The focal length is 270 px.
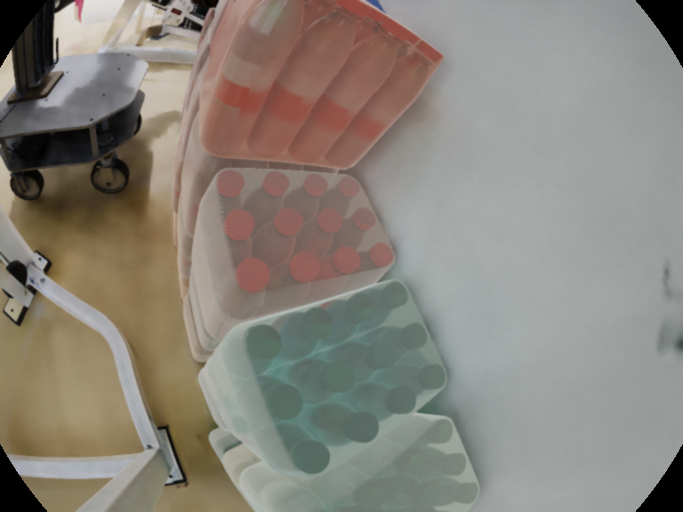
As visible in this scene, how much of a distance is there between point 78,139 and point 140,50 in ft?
3.89

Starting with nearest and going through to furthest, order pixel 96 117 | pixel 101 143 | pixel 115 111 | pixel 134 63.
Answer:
pixel 96 117 → pixel 115 111 → pixel 101 143 → pixel 134 63

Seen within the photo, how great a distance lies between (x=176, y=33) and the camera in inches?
53.78

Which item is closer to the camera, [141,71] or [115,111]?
[115,111]

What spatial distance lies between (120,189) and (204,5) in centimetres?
74.4

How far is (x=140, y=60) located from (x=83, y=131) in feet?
1.16

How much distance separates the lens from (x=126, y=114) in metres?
0.67

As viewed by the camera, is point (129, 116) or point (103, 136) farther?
point (129, 116)

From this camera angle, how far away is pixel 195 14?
3.341 ft

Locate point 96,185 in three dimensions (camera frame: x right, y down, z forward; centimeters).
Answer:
(-91.6, -26.4, 68.3)

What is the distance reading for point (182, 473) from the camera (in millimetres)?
498

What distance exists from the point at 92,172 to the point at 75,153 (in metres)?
0.13

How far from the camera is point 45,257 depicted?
1.683 feet

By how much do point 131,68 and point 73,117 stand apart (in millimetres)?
341

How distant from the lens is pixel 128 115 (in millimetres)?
671

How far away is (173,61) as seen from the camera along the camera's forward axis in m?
1.26

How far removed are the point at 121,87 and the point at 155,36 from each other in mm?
1675

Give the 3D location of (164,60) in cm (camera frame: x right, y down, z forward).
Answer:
(-121.1, -133.9, 121.2)

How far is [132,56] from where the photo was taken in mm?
616

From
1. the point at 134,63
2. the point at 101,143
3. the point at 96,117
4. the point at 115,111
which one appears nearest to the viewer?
the point at 96,117

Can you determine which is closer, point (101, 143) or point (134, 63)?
point (101, 143)

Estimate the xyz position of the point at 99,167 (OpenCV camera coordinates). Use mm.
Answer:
(-830, -303, 618)

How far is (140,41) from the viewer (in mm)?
1034
